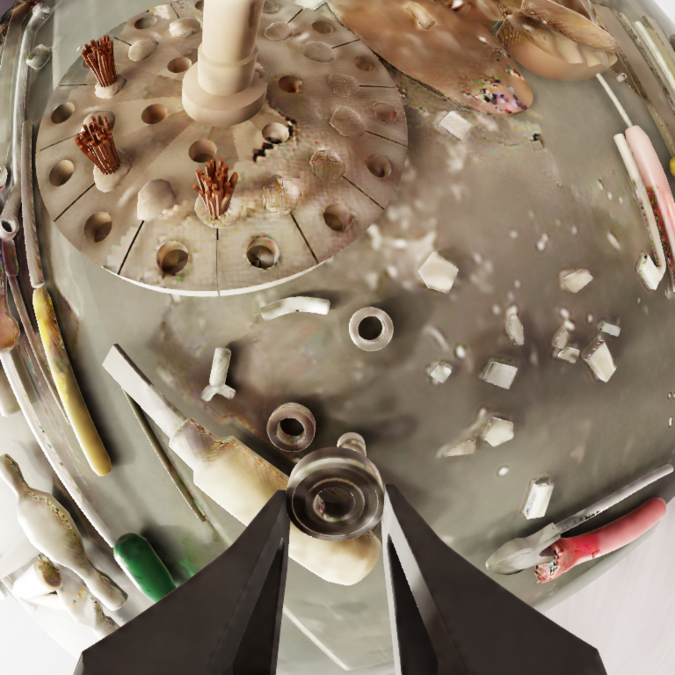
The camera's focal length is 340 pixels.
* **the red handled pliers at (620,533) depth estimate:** 129 millimetres
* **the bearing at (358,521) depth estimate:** 92 millimetres
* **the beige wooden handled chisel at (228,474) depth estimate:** 111 millimetres
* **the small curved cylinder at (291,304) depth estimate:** 123 millimetres
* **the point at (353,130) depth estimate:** 98 millimetres
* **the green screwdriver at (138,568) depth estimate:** 127 millimetres
